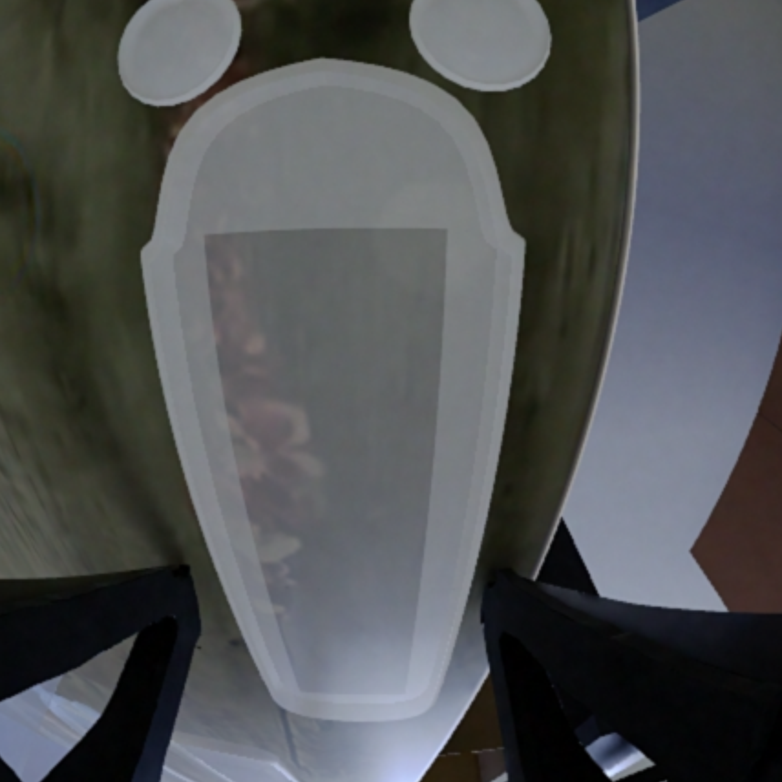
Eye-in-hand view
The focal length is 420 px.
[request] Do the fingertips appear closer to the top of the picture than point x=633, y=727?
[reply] Yep.
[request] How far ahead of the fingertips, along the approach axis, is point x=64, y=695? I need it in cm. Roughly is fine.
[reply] Approx. 5 cm.
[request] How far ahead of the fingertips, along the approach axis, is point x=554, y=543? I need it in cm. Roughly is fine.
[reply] Approx. 23 cm.
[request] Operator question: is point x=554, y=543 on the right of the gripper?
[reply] yep
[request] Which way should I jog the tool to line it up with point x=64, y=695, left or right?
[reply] The answer is left.
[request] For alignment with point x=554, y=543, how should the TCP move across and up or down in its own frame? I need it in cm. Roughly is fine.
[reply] You'd move 16 cm to the right and 12 cm down.
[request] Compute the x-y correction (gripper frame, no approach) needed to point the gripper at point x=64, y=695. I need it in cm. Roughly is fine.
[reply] The sideways and vertical offset from the gripper's axis to point x=64, y=695 is 16 cm to the left and 14 cm down.
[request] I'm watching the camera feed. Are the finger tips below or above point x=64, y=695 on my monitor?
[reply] The finger tips appear above point x=64, y=695 in the shot.
